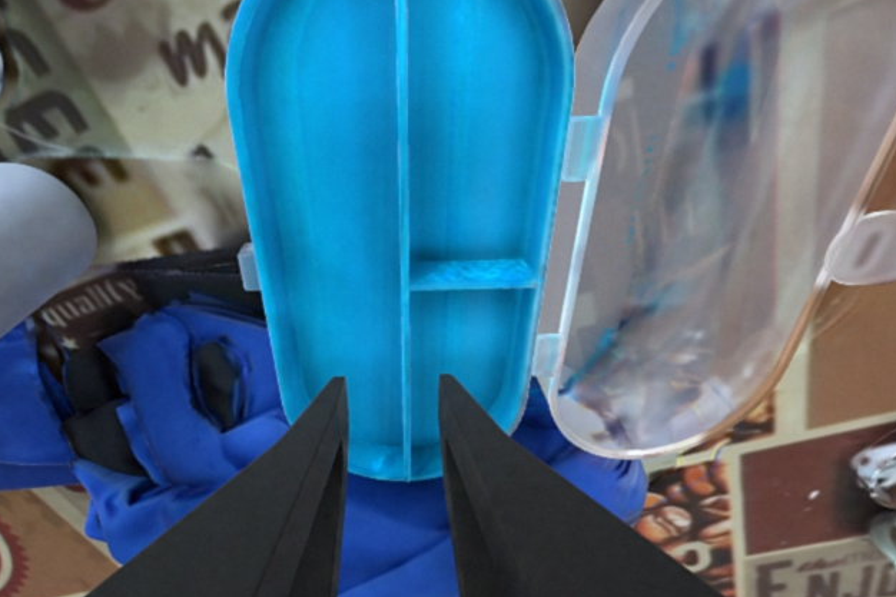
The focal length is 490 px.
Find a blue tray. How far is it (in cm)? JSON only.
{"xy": [375, 158], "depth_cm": 11.0}
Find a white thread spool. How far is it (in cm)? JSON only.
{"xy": [20, 226], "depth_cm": 14.6}
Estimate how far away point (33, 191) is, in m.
0.156
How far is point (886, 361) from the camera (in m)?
0.210
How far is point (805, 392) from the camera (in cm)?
22.0
